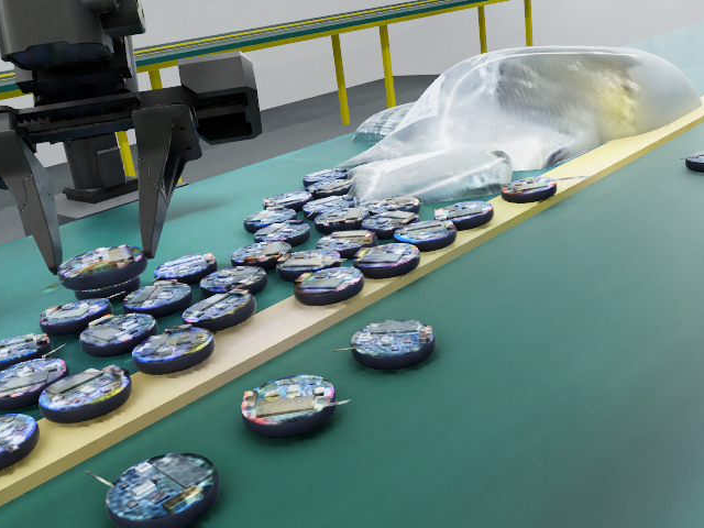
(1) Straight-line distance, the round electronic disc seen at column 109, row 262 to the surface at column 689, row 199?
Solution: 0.445 meters
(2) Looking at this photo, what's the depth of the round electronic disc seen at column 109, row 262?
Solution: 0.395 meters
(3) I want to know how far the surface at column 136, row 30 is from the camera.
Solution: 0.389 meters
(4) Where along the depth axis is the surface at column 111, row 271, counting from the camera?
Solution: 0.391 meters
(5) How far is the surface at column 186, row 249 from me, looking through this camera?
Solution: 0.639 meters
